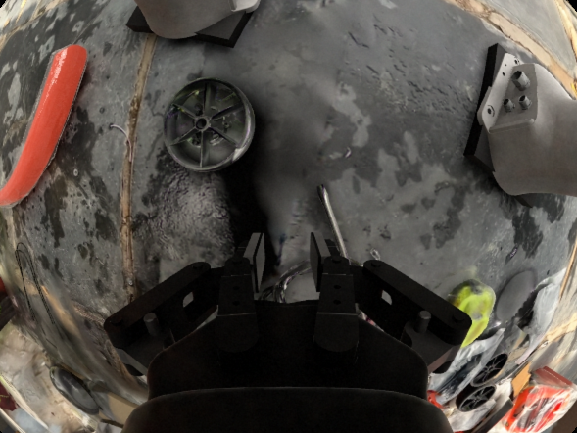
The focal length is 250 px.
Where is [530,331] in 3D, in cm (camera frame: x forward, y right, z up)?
(30.4, 52.8, -24.8)

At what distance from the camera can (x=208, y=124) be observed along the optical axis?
9.34 inches

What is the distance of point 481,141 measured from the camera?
24.0cm

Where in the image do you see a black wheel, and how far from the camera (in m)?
(488,389), 0.345 m

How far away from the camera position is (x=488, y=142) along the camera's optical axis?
0.240m

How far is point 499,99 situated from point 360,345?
0.371 m

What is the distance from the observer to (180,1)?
0.546 ft

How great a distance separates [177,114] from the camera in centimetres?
26.2

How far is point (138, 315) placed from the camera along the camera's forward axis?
72 millimetres

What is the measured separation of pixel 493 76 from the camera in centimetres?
21.9

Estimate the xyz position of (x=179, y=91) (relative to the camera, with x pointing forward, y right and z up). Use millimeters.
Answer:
(232, -121, 140)

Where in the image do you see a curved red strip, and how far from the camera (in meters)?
[36,134], 0.211 meters

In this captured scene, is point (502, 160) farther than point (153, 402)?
Yes

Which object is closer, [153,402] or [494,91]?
[153,402]

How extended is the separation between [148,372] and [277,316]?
4.6cm

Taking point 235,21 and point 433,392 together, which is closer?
point 235,21

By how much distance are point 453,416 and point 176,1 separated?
94.1 centimetres

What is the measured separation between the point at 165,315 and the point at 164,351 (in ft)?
0.080

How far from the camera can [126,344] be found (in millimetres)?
64
